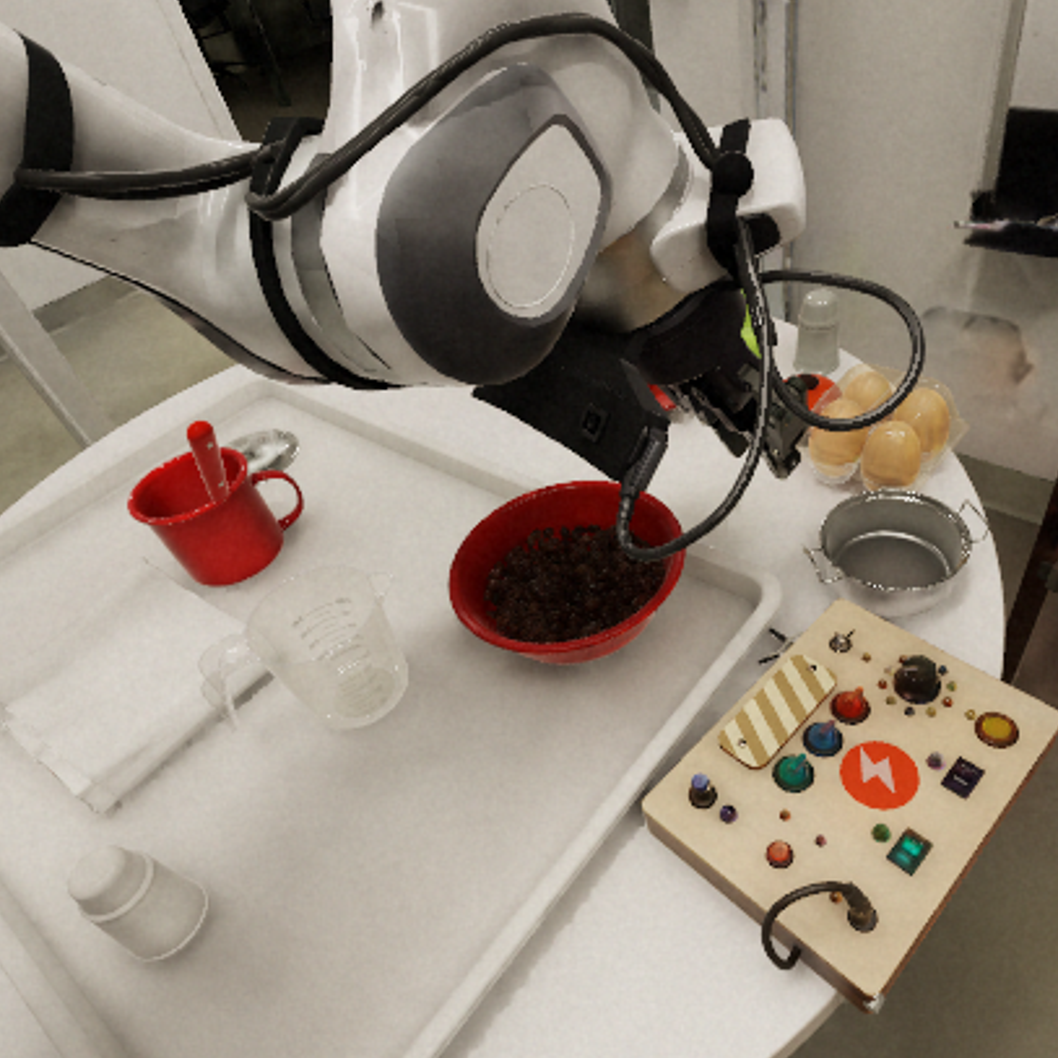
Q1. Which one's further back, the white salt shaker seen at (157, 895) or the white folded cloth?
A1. The white folded cloth

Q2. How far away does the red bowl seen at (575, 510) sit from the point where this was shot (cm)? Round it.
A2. Approx. 59cm

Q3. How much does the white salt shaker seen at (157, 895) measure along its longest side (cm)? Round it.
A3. Approx. 8cm

